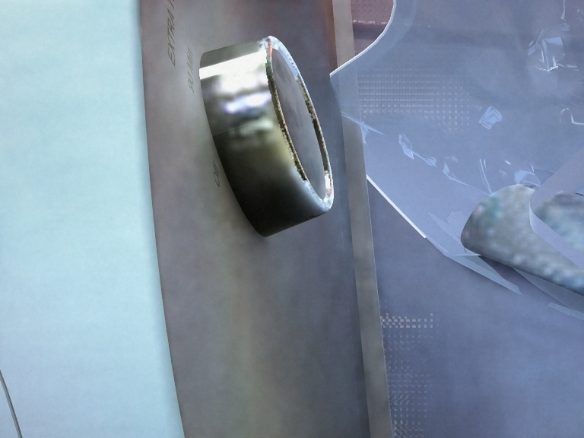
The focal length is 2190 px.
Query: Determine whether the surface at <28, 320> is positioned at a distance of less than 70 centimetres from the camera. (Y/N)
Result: Y
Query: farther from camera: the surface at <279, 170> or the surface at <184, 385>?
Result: I'd go with the surface at <279, 170>.
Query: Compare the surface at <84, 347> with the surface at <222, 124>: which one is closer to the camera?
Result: The surface at <84, 347> is nearer.
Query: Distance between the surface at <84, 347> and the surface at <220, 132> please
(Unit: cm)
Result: My estimate is 11.7 centimetres.
